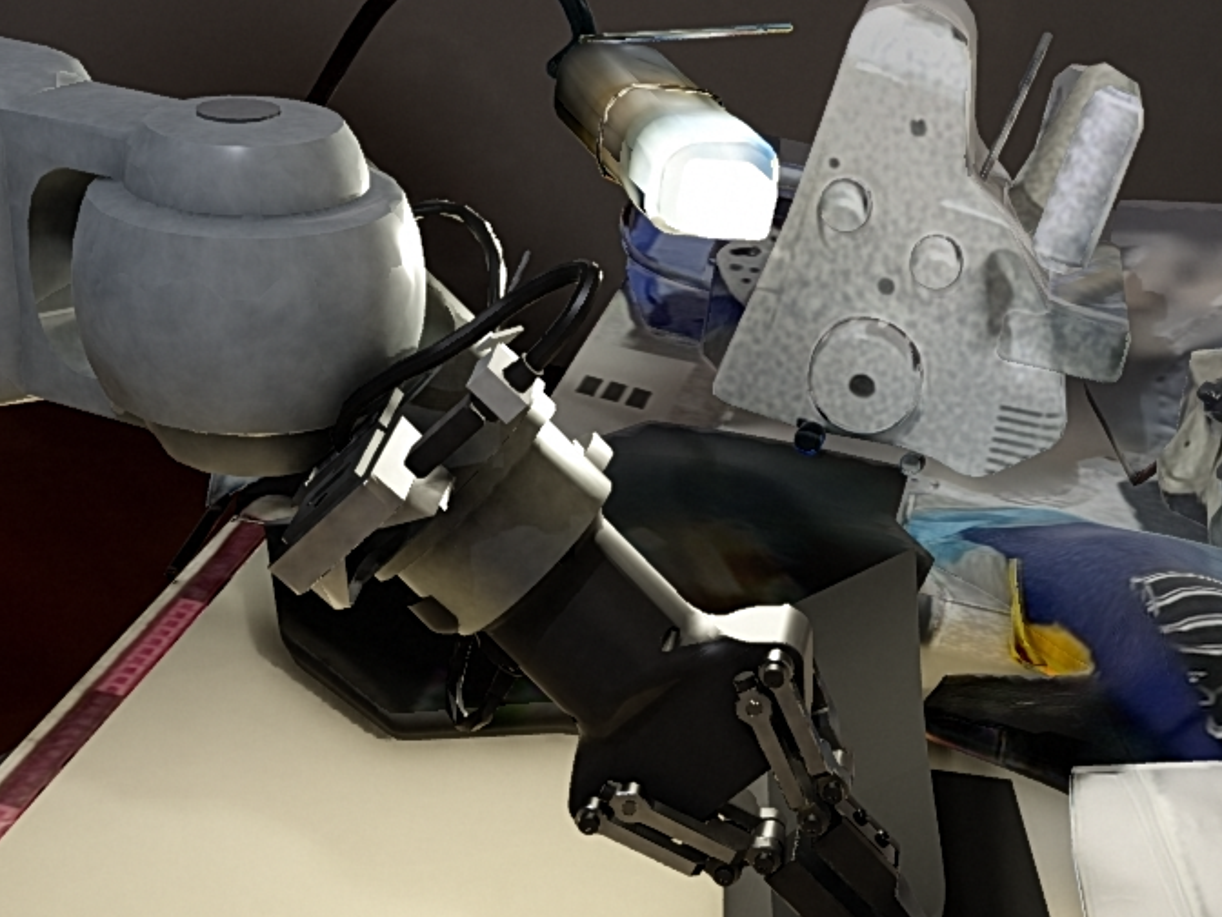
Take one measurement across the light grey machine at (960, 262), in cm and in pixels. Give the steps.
Physical span ≈ 22.6 cm
Endpoints: (805, 163), (1123, 366)
Apparent span = √((1123 − 805)² + (366 − 163)²) = 377 px
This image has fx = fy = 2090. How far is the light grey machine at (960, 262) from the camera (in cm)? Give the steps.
Depth = focal length × physical span / apparent span = 2090 × 22.6 / 377 = 125.3 cm
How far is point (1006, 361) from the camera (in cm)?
126.9
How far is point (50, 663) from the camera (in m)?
2.35
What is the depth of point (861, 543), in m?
1.14
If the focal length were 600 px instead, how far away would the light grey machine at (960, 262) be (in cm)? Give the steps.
Depth = focal length × physical span / apparent span = 600 × 22.6 / 377 = 36.0 cm
